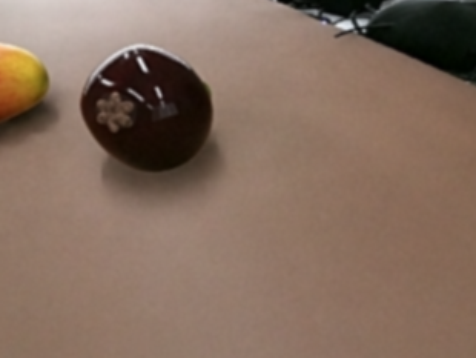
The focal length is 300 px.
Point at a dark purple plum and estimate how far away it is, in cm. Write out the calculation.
Location: (172, 114)
Edges: (102, 63), (195, 156)
Span in the image = √((195 − 102)² + (156 − 63)²) = 132 px
Actual span ≈ 6.1 cm
Distance = focal length × actual span / span in the image = 300 × 6.1 / 132 = 13.9 cm
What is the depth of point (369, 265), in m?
0.12
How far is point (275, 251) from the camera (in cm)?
12.0
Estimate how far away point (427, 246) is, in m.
0.12
